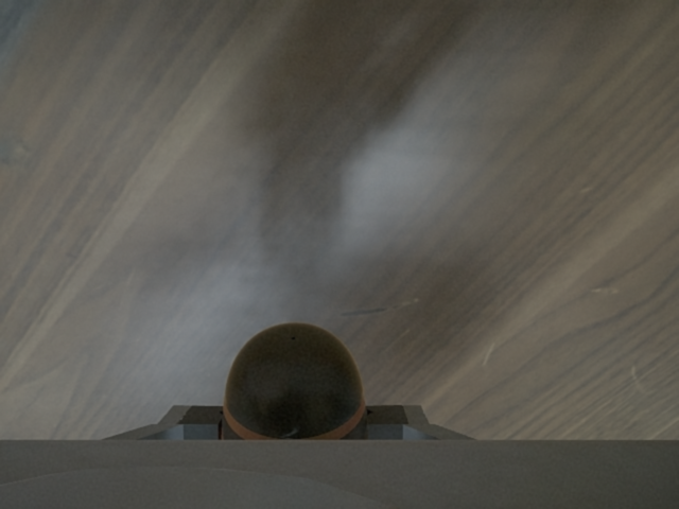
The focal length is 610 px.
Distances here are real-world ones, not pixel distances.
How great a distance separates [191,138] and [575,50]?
0.161 meters

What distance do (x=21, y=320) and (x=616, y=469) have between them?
284 mm

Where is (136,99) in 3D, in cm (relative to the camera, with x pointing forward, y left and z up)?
(25.4, 8.4, 6.4)

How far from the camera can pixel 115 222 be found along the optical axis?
27.7 centimetres

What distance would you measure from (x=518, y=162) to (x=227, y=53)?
0.130m

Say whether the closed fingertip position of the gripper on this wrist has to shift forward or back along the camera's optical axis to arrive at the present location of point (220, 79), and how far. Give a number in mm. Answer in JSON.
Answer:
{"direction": "forward", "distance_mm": 86}

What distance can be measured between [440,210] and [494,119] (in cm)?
4.5

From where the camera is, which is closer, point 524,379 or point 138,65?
point 138,65

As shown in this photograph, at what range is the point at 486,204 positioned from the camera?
0.896ft

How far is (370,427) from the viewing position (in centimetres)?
14.4

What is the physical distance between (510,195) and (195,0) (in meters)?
0.154

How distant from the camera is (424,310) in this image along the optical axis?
29.6cm

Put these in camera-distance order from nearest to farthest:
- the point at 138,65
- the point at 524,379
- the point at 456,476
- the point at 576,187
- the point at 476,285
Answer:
the point at 456,476
the point at 138,65
the point at 576,187
the point at 476,285
the point at 524,379

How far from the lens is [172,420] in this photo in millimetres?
146

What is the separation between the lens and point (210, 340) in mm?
304

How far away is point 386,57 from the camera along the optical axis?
0.808 feet

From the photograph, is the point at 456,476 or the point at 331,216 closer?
the point at 456,476

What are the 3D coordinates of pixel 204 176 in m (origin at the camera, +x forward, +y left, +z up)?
(0.268, 0.059, 0.034)

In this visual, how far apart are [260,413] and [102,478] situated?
0.097 meters

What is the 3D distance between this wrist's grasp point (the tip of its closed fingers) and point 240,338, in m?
0.145

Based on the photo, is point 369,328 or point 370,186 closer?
point 370,186

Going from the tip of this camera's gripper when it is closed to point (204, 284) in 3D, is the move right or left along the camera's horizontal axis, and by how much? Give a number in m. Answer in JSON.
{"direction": "left", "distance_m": 0.053}

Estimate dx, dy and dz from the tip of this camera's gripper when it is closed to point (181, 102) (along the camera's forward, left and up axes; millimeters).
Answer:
(90, 54, 111)

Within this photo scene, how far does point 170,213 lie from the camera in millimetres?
275

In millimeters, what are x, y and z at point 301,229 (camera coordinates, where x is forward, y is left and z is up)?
(278, 17, 11)

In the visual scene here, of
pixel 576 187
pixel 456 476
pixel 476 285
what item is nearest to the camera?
pixel 456 476

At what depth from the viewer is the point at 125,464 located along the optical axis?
0.325ft
